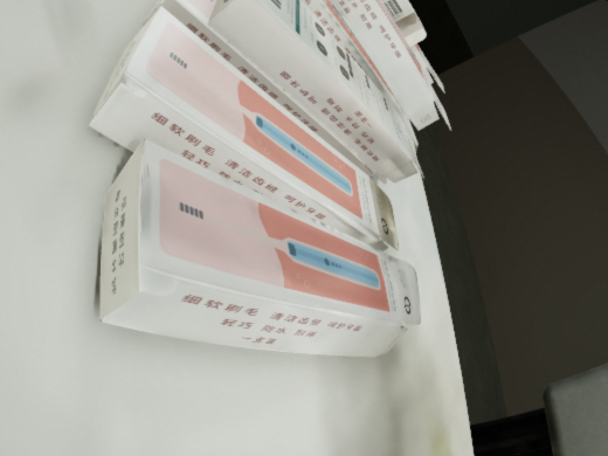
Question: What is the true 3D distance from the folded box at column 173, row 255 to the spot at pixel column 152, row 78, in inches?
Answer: 2.5

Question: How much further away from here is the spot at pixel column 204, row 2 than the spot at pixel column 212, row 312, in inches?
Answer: 1.7

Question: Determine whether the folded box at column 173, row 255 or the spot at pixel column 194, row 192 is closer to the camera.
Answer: folded box at column 173, row 255

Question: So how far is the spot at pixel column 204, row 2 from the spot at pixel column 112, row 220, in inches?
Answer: 4.7

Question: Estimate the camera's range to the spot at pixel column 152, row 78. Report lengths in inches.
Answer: 4.3

